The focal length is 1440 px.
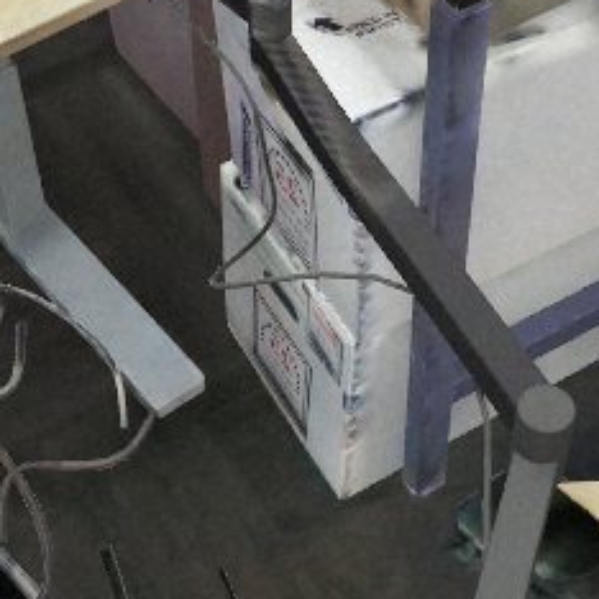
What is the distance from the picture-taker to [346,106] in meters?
1.354

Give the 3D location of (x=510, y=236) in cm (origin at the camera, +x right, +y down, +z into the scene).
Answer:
(23.7, -7.1, 161.3)

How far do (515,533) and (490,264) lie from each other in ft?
3.029

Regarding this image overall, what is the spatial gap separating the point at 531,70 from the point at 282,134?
0.281 metres

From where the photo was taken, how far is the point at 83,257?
2.067 m

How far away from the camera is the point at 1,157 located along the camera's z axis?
196.7 centimetres

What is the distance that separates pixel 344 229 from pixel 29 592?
29.35 inches

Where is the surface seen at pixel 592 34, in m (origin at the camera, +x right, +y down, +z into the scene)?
(0.294, -0.266, 1.438)

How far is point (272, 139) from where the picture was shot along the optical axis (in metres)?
1.590

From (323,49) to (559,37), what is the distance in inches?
9.17

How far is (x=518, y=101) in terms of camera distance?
144.8 centimetres

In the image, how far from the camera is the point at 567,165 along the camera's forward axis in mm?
1575

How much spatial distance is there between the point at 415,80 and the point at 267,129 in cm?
26.5

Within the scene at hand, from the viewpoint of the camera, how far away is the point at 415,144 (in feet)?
4.629

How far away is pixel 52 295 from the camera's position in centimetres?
203.1

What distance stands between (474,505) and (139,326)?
1.741ft

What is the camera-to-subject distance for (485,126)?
1449mm

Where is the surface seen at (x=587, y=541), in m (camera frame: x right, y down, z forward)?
(0.347, 0.291, 1.749)
